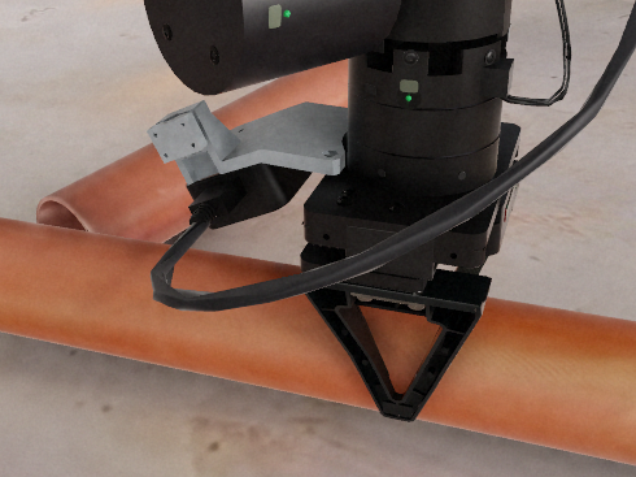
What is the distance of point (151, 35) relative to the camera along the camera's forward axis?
2.847 feet

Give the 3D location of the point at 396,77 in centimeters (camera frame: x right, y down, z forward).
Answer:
(2.7, -5.5, 30.5)

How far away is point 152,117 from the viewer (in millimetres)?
711

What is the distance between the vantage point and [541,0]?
2.974 feet

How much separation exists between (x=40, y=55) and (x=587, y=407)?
2.147ft

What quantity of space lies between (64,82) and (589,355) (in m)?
0.57

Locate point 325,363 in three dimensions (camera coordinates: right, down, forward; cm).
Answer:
(0.3, 5.2, 37.5)

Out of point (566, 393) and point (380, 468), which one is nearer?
point (566, 393)

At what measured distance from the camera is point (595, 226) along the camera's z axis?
1.823 ft

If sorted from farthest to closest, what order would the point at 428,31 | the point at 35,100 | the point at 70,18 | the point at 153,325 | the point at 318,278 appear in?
the point at 70,18, the point at 35,100, the point at 153,325, the point at 428,31, the point at 318,278

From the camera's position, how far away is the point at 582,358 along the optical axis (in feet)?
1.15

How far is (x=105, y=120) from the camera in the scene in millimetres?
710

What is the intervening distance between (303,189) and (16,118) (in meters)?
0.27

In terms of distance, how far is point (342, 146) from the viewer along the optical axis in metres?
0.34

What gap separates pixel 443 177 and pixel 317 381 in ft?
0.36

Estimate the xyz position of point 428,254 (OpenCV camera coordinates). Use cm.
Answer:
(3.8, 0.5, 30.7)

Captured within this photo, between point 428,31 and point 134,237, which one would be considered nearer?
point 428,31

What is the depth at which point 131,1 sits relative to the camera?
0.96m

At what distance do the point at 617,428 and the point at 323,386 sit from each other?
0.12m

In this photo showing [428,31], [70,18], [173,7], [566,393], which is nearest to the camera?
[173,7]

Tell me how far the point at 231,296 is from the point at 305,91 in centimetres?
38.7

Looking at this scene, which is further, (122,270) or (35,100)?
(35,100)

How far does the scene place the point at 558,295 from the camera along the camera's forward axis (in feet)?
1.64
